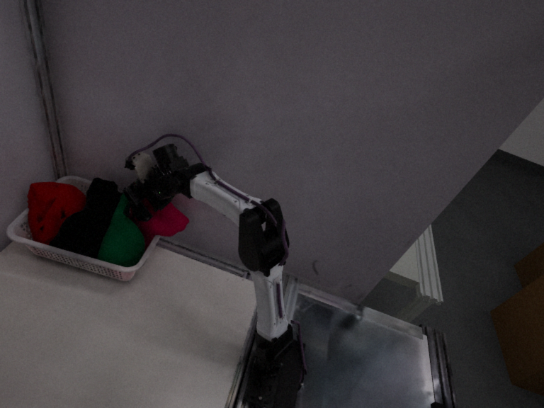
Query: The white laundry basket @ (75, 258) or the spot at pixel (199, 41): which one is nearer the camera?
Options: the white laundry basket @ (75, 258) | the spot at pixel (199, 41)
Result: the spot at pixel (199, 41)
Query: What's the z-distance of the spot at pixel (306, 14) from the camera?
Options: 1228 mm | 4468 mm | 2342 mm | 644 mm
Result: 644 mm
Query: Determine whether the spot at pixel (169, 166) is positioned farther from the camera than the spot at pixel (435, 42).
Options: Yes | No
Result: Yes
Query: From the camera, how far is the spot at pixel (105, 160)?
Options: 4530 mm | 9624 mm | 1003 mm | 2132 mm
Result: 1003 mm
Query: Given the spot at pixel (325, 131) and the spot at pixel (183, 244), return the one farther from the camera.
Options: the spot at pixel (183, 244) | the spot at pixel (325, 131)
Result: the spot at pixel (183, 244)
